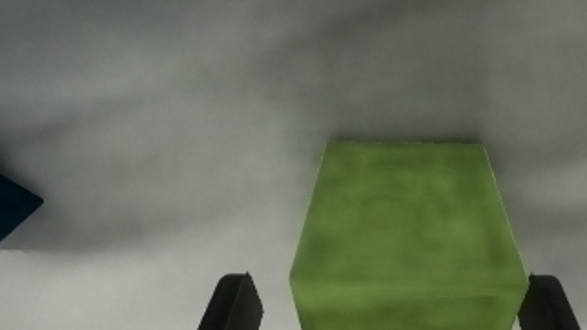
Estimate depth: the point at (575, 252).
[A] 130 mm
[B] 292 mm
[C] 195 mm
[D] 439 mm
[A] 130 mm
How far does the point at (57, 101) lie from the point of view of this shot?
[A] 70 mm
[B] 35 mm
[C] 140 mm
[C] 140 mm
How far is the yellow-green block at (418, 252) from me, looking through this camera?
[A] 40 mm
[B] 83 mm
[B] 83 mm
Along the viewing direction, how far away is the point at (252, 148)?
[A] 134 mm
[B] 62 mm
[A] 134 mm
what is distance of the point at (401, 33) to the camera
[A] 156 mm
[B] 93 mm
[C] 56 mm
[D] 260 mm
[B] 93 mm
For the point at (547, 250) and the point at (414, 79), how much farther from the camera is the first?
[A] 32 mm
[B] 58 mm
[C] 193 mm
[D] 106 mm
[A] 32 mm
